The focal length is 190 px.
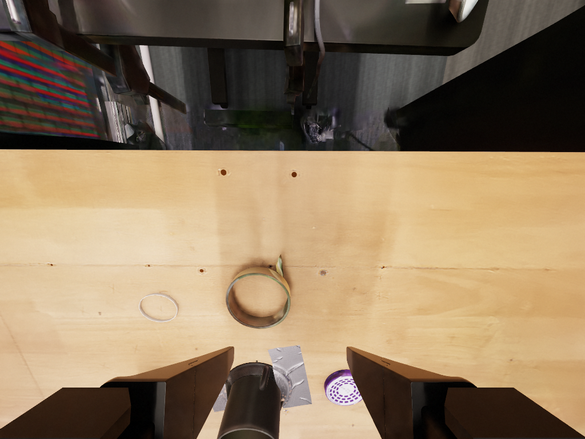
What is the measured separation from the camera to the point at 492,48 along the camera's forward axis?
2.934 feet

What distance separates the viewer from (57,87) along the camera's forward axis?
27.28 inches

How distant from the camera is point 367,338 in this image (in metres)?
0.276

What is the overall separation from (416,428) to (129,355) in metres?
0.385

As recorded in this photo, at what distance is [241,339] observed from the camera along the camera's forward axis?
278 mm

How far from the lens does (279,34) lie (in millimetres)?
196

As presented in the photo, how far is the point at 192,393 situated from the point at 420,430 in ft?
0.336

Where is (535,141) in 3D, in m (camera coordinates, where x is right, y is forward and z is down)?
(0.575, 0.447, -0.185)

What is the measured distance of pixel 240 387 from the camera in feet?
0.890

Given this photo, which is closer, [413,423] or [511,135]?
[413,423]

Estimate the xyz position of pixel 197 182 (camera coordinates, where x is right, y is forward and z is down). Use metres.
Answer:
(-0.110, 0.219, -0.043)

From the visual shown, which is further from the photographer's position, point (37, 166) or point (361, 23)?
point (37, 166)

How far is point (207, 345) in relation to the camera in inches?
11.09

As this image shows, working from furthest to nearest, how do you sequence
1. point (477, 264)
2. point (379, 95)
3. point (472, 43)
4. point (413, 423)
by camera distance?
point (379, 95), point (477, 264), point (472, 43), point (413, 423)

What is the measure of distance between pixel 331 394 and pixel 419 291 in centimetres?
21.1

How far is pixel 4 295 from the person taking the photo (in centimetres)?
26.1

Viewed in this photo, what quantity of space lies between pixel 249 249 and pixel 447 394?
0.676ft
